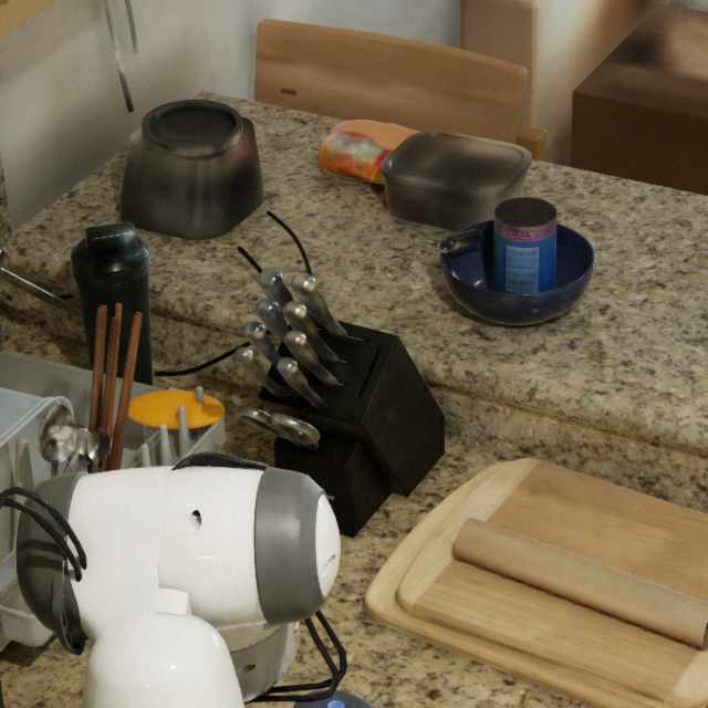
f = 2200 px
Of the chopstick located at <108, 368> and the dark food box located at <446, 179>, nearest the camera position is the chopstick.
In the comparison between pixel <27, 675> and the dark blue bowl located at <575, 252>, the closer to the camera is pixel <27, 675>.
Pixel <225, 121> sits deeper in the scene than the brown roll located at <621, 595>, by 1.9 ft.
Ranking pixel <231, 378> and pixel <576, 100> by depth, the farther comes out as pixel <576, 100>.
